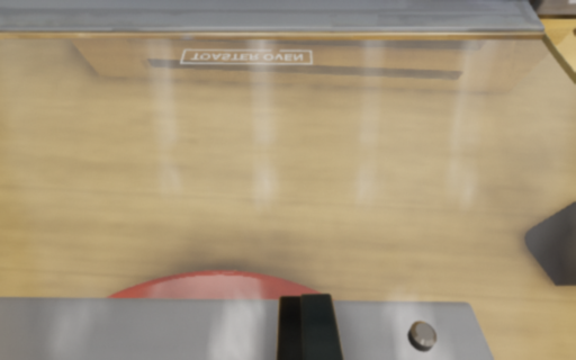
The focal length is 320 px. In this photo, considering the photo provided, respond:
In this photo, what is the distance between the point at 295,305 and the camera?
68mm

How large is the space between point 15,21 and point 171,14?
7.5 cm

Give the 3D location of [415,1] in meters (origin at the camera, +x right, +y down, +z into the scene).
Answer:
(0.065, -0.091, 0.164)

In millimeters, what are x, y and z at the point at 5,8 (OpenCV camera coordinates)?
(-143, -87, 163)

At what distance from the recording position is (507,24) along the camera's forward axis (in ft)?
0.507

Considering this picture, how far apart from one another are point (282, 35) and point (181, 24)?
49 mm

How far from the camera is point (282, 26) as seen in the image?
15.4 centimetres

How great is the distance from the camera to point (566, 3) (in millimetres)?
162

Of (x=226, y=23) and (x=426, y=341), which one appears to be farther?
(x=226, y=23)

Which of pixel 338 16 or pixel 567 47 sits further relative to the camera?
pixel 567 47

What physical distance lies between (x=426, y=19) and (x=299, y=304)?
0.152m

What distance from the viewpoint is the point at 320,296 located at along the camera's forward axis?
0.071 metres

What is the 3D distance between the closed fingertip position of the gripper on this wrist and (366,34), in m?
0.135

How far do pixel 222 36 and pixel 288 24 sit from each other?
0.107 ft

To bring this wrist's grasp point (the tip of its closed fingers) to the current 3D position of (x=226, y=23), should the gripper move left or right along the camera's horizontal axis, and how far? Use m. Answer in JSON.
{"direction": "left", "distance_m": 0.034}

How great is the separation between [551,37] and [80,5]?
0.260 metres

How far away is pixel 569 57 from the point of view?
0.808 ft

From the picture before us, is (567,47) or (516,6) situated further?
(567,47)

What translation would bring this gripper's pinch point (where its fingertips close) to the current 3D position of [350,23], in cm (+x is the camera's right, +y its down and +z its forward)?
(2.6, -11.2, 7.9)

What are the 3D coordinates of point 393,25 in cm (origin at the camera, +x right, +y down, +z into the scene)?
(5.1, -7.4, 15.4)

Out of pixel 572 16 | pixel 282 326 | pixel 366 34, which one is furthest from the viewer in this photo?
pixel 572 16

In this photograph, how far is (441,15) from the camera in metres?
0.159

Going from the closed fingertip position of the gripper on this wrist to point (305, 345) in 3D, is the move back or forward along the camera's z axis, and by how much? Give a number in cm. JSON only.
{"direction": "back", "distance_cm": 1.9}

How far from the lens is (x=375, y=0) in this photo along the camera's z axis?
0.541 feet

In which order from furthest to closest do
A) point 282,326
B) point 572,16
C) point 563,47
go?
point 563,47 → point 572,16 → point 282,326

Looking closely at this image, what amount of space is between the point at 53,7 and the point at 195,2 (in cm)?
7.1

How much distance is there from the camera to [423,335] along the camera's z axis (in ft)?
0.212
